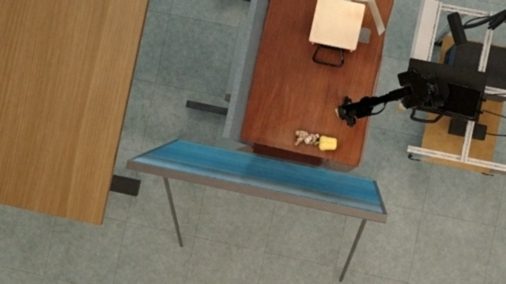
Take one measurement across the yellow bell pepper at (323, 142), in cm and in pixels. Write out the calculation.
True size ≈ 6.8 cm
Edge pixels: (315, 142), (336, 142)
Size in pixels = 336 - 315 = 21 px
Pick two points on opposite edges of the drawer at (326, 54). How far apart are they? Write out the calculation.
True size ≈ 9.6 cm
Edge pixels: (314, 52), (343, 58)
Size in pixels = √((343 - 314)² + (58 - 52)²) = 30 px
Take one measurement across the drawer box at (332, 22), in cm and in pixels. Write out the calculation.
True size ≈ 15.3 cm
Edge pixels: (313, 19), (360, 28)
Size in pixels = √((360 - 313)² + (28 - 19)²) = 48 px
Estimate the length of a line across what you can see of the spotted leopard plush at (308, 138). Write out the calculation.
True size ≈ 6.4 cm
Edge pixels: (298, 138), (318, 138)
Size in pixels = 318 - 298 = 20 px
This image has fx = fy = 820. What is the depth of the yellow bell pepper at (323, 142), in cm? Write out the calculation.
Distance = focal length · true size / size in pixels = 820 · 6.8 / 21 = 265.5 cm
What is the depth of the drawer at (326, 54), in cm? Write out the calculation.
Distance = focal length · true size / size in pixels = 820 · 9.6 / 30 = 262.4 cm
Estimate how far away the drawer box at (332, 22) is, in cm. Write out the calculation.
Distance = focal length · true size / size in pixels = 820 · 15.3 / 48 = 261.4 cm
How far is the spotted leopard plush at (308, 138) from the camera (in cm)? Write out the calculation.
Distance = focal length · true size / size in pixels = 820 · 6.4 / 20 = 262.4 cm
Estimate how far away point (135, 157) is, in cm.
274.5
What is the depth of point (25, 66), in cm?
278.1
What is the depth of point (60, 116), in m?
2.77
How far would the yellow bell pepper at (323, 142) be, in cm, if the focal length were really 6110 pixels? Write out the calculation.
Distance = focal length · true size / size in pixels = 6110 · 6.8 / 21 = 1978.5 cm
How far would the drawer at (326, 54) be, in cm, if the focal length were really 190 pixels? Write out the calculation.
Distance = focal length · true size / size in pixels = 190 · 9.6 / 30 = 60.8 cm
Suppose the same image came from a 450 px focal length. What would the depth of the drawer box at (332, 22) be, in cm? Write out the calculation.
Distance = focal length · true size / size in pixels = 450 · 15.3 / 48 = 143.4 cm
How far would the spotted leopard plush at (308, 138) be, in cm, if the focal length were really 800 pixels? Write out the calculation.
Distance = focal length · true size / size in pixels = 800 · 6.4 / 20 = 256.0 cm
